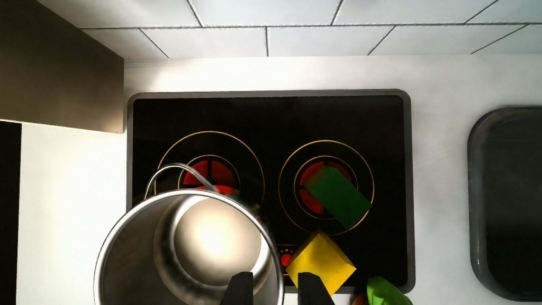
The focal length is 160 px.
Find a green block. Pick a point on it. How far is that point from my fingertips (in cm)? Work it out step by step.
Where the fingertips would meet: pixel (275, 284), depth ≈ 10.1 cm
Green block: pixel (345, 209), depth ≈ 11.4 cm
Forward = object depth - fingertip depth = 11.4 - 10.1 = 1.3 cm
Right of the fingertips ≈ 5.1 cm
Down from the fingertips ≈ -4.3 cm
Total distance = √(forward² + right² + down²) = √(1.3² + 5.1² + (-4.3)²) = 6.8 cm
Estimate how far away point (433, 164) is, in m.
0.153
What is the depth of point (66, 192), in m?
0.160
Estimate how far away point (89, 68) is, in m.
0.130
